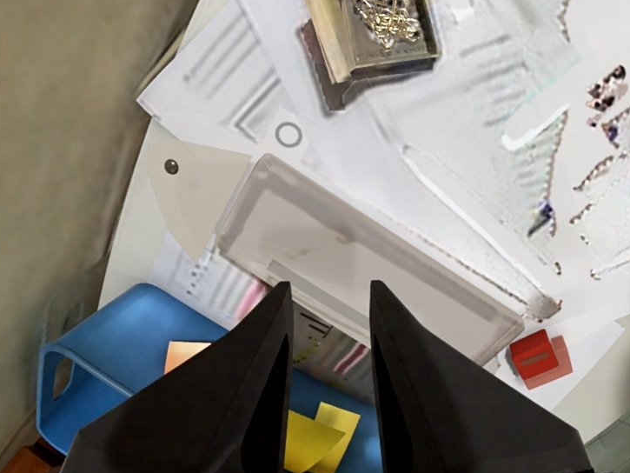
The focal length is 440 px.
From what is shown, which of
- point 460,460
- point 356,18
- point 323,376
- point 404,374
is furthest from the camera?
point 323,376

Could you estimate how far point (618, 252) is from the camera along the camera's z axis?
0.742 ft

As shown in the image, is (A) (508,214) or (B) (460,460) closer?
(B) (460,460)

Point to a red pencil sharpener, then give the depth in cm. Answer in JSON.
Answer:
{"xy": [539, 369], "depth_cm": 26.1}

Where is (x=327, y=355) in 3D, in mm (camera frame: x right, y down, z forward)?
(8, 85, 309)

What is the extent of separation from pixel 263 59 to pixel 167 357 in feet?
0.61

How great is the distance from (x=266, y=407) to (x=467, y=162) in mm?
172

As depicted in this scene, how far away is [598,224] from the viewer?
220 millimetres

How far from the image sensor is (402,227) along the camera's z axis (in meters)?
0.25

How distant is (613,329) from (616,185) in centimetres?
11.2

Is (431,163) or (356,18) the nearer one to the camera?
(356,18)

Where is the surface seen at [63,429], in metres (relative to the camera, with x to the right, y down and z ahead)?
(-0.219, 0.171, 0.316)

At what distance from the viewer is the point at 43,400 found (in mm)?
268

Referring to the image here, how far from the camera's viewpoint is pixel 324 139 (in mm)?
231

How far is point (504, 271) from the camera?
0.814 ft

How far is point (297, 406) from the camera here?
290 millimetres

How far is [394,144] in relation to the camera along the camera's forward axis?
22.5cm

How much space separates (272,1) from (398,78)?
3.00 inches
